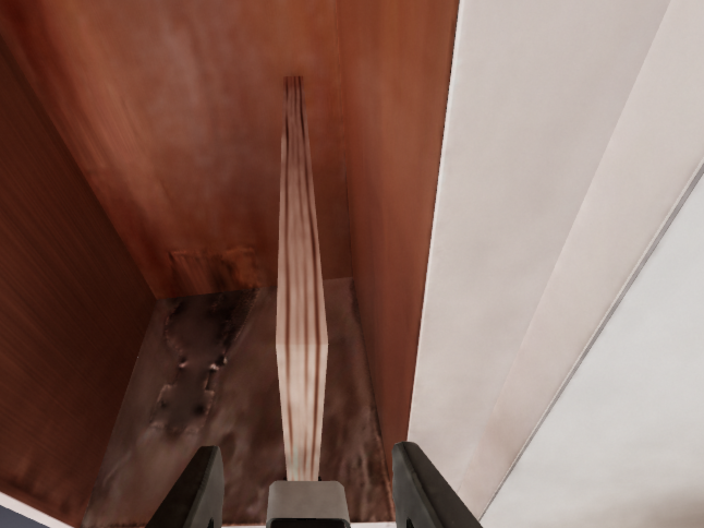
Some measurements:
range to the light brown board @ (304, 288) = 13.5 centimetres
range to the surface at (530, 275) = 13.2 centimetres
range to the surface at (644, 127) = 9.4 centimetres
